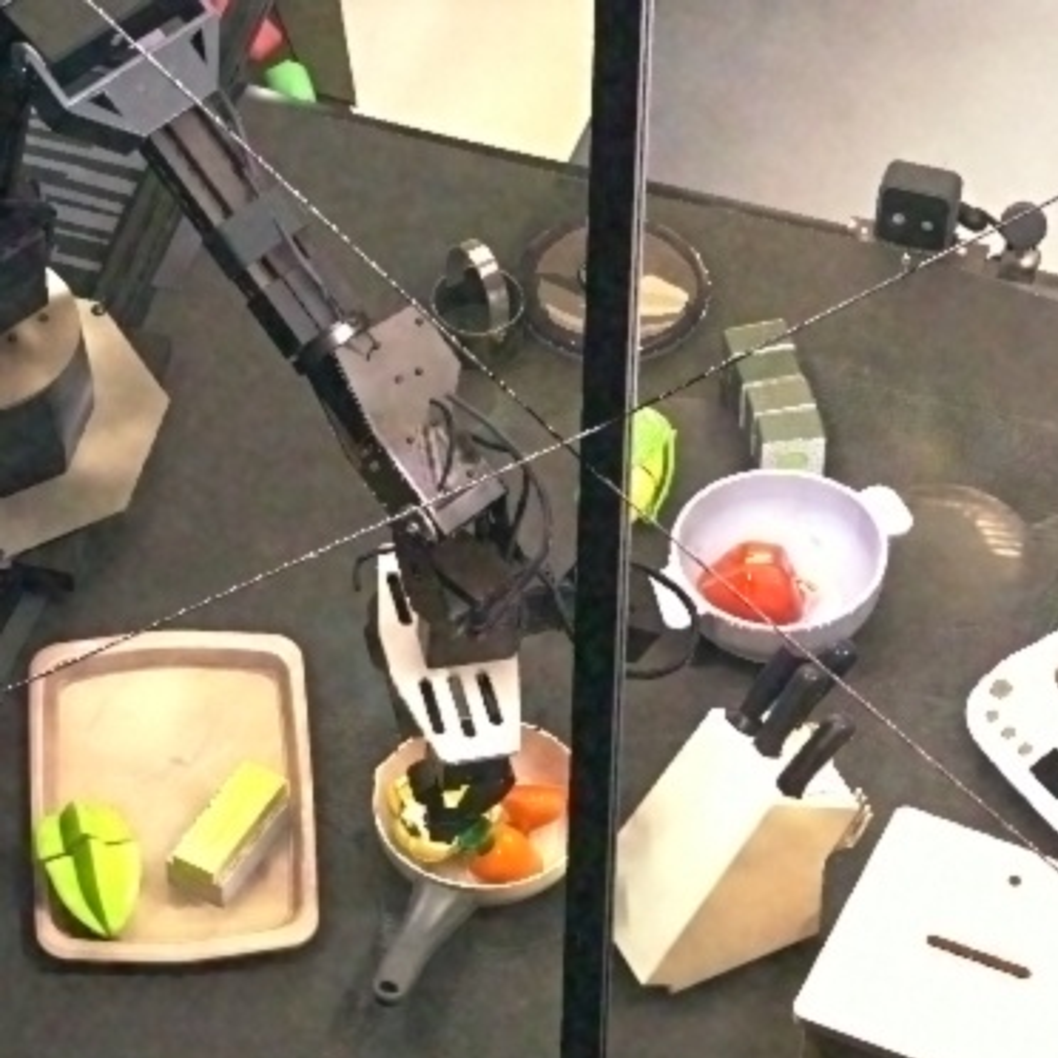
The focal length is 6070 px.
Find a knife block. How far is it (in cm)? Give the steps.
Location: (689, 874)
Endpoints: (625, 821), (821, 887)
Size in the image = √((821 - 625)² + (887 - 821)²) = 207 px
Physical size ≈ 10.9 cm
Distance from the camera = focal length · physical size / size in the image = 6070 · 10.9 / 207 = 319.6 cm
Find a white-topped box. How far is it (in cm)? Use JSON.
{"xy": [1002, 994], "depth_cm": 309.6}
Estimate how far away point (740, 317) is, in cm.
353.1
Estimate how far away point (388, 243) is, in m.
3.550
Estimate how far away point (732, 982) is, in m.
3.227
